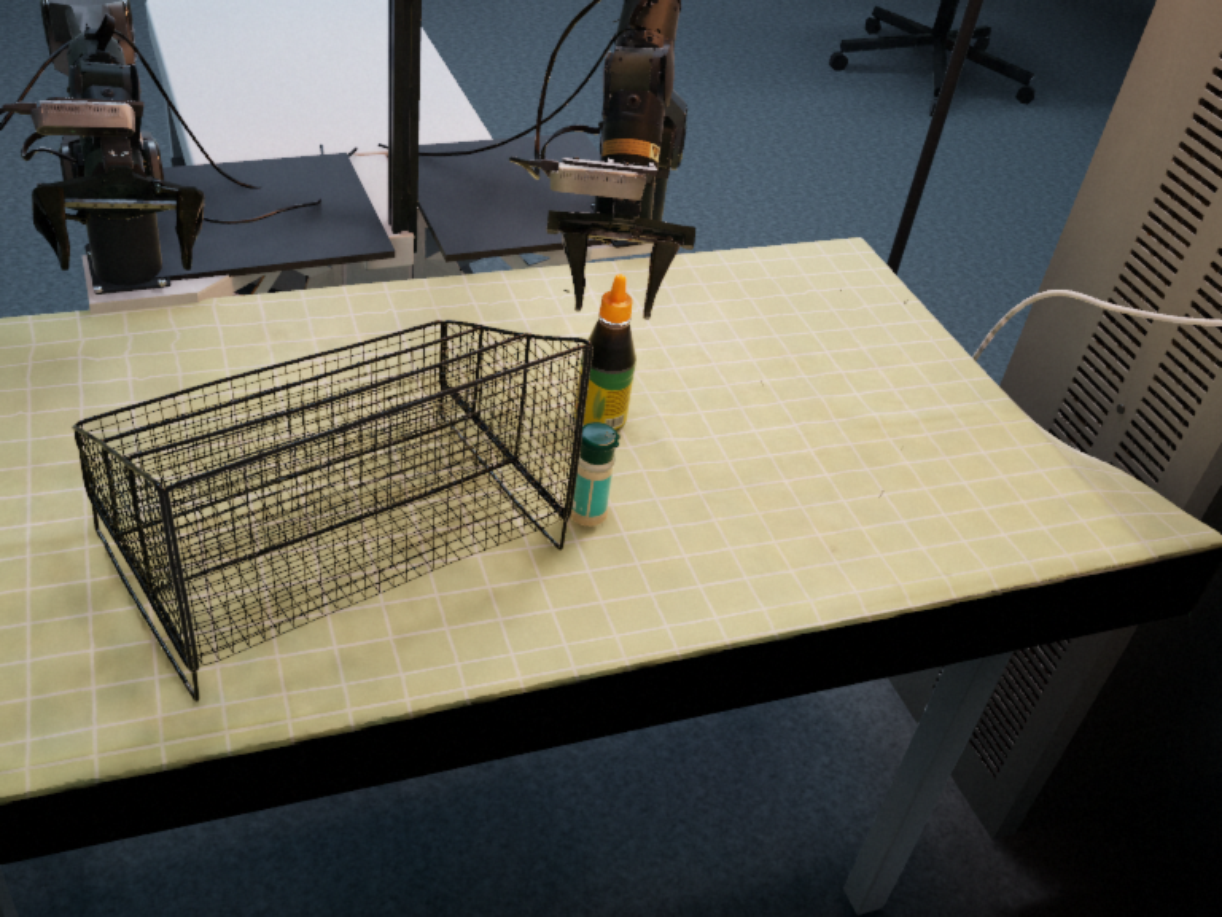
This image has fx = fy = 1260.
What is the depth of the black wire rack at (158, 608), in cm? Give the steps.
Actual size ≈ 40.3 cm
Edges: (114, 567), (582, 430)
Size in pixels = √((582 − 114)² + (567 − 430)²) = 488 px
Distance = focal length × actual size ÷ size in pixels = 1260 × 40.3 ÷ 488 = 104.1 cm
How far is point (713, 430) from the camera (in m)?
1.325
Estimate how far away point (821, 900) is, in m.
1.764
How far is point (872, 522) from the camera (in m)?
1.248
